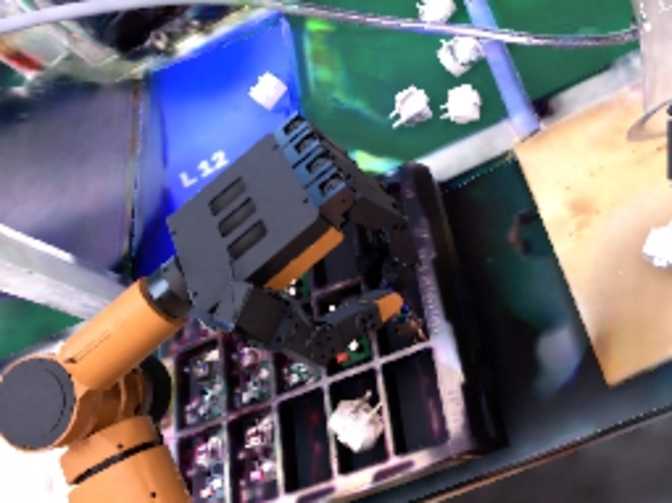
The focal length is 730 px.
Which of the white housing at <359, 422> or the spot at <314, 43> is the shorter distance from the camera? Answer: the white housing at <359, 422>
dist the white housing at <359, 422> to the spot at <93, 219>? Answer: 67.7 centimeters
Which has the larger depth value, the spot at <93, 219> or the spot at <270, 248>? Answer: the spot at <93, 219>
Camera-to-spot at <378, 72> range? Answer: 107.6 centimeters
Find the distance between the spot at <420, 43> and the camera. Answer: 105.4 centimeters
